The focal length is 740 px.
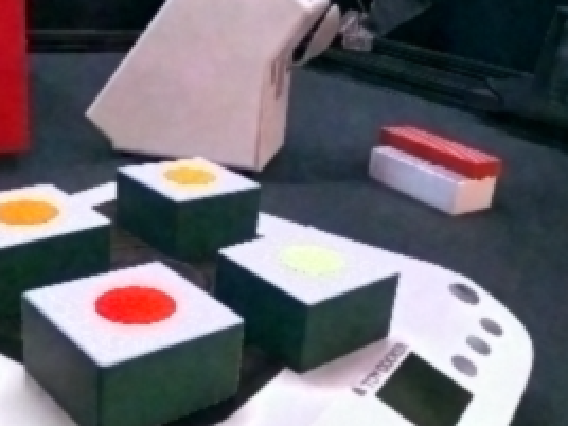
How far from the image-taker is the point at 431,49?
98.9cm

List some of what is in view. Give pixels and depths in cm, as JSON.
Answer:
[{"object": "sushi slice", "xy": [43, 238], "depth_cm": 20.0}, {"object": "white block", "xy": [229, 90], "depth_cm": 42.3}]

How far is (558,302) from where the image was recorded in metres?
0.33

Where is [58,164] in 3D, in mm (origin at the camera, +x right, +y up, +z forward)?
(-128, 27, 430)

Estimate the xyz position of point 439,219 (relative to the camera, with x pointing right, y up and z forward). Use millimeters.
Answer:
(87, -4, 412)

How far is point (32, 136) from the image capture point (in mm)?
475

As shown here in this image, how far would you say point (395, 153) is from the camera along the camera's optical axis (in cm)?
45.5

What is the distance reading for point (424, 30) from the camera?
3.235ft

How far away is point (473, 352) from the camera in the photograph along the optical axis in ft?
0.72

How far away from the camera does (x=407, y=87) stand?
76.3cm

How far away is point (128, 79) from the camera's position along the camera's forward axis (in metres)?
0.43

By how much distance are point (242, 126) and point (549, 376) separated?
9.01 inches

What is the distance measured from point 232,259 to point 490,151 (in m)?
0.41
